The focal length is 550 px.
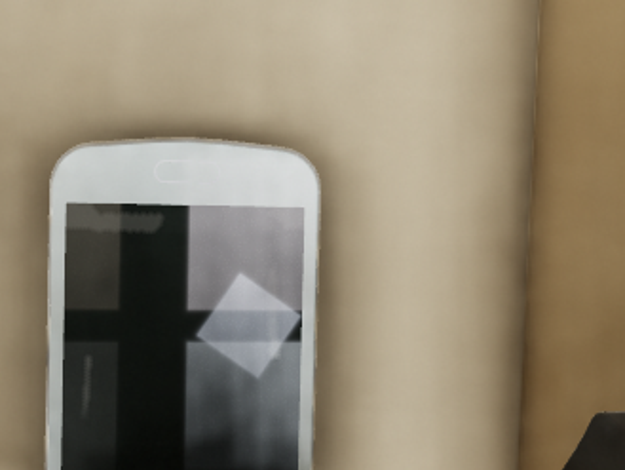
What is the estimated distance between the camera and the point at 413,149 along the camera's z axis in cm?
16.2

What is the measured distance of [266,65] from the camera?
0.492 ft

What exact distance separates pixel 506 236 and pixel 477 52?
5.3 centimetres

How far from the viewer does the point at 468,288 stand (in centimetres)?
17.1

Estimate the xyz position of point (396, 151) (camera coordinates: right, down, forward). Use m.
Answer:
(0.022, -0.024, 0.161)

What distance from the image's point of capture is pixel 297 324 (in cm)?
14.0

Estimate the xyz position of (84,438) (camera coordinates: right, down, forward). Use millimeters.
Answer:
(-56, 49, 131)

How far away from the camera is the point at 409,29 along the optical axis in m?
0.157

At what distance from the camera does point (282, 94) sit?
15.2cm

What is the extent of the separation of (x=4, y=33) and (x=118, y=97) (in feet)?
0.116

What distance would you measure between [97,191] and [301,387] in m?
0.070

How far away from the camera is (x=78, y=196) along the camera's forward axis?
124mm

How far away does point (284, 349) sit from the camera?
0.458ft

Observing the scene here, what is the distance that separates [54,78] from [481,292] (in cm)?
13.5

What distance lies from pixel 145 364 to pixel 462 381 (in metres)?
0.093

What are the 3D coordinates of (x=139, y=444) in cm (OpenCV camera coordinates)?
(-4.3, 5.1, 13.4)

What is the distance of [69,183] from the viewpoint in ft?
0.405
